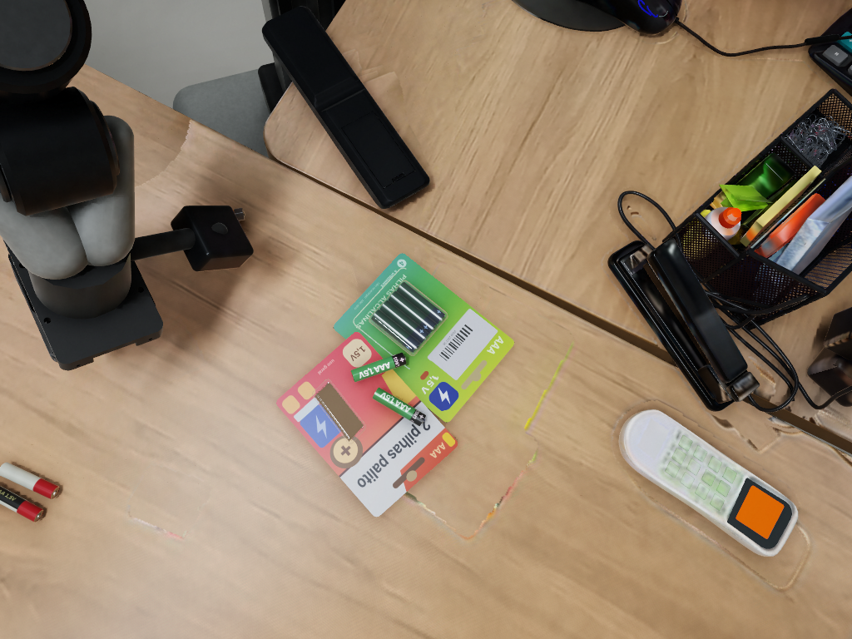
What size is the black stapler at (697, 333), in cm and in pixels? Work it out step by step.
Physical size ≈ 15.6 cm
Endpoints: (633, 241), (743, 399)
Apparent size = √((743 − 633)² + (399 − 241)²) = 193 px
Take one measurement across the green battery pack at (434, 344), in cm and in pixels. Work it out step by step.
Physical size ≈ 12.2 cm
Endpoints: (367, 288), (481, 383)
Apparent size = √((481 − 367)² + (383 − 288)²) = 148 px
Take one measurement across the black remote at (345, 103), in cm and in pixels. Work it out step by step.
Physical size ≈ 4.9 cm
Endpoints: (320, 122), (366, 89)
Apparent size = √((366 − 320)² + (122 − 89)²) = 57 px
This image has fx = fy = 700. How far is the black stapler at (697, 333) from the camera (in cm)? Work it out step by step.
Distance from the camera = focal length × physical size / apparent size = 700 × 15.6 / 193 = 56.6 cm
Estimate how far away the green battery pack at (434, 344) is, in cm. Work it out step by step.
Distance from the camera = focal length × physical size / apparent size = 700 × 12.2 / 148 = 57.7 cm
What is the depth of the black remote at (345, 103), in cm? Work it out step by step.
Distance from the camera = focal length × physical size / apparent size = 700 × 4.9 / 57 = 60.2 cm
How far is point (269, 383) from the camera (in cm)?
55.7
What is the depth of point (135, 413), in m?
0.543
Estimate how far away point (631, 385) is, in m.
0.580
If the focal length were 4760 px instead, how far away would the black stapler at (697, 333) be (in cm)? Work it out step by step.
Distance from the camera = focal length × physical size / apparent size = 4760 × 15.6 / 193 = 384.7 cm
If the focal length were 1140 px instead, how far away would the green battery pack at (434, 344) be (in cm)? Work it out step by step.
Distance from the camera = focal length × physical size / apparent size = 1140 × 12.2 / 148 = 94.0 cm
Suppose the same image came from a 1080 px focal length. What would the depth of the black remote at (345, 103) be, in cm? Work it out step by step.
Distance from the camera = focal length × physical size / apparent size = 1080 × 4.9 / 57 = 92.8 cm
